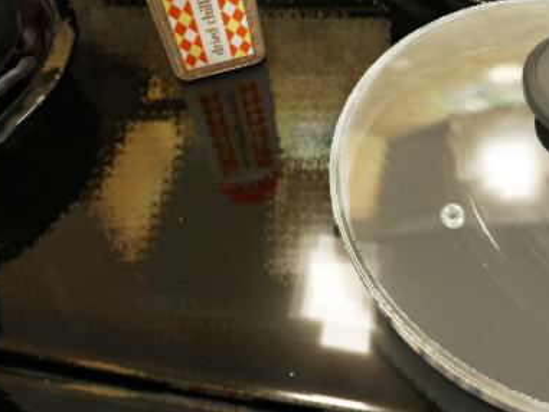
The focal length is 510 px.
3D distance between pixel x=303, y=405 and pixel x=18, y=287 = 14.1 cm
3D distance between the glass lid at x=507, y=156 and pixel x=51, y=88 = 26.1 cm
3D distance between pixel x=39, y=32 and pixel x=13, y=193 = 16.1 cm
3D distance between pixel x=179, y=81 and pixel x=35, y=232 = 11.3 cm
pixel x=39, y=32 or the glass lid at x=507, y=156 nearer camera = The glass lid at x=507, y=156
